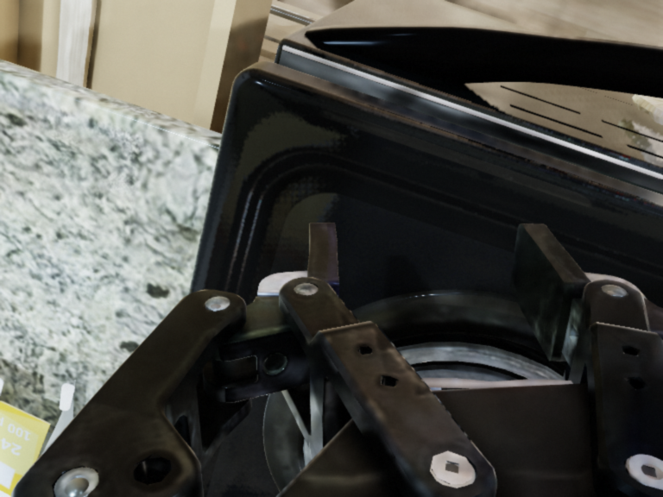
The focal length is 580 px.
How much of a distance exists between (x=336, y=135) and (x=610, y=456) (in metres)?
0.162

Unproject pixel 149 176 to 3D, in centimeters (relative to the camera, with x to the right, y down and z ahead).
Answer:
(-9.6, -3.8, 30.7)

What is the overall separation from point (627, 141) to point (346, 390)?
24.9 centimetres

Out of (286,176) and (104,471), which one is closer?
(104,471)

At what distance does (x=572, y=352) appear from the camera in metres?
0.133

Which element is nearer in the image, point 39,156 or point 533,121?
point 533,121

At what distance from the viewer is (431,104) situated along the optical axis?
251mm

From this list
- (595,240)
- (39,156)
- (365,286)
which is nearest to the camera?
(595,240)

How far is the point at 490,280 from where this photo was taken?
24.4cm

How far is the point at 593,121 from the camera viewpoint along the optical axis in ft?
0.997

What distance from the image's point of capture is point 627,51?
0.265 metres

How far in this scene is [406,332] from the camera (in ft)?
0.840

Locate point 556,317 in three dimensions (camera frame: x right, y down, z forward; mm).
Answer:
(53, 16, 138)

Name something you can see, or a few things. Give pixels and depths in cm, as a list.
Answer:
- stove burner coil (434, 354): 25.0 cm

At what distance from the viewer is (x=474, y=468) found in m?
0.075

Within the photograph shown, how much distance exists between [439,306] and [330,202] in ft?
0.213

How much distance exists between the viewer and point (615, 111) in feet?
1.178

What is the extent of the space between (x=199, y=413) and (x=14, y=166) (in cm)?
25.7
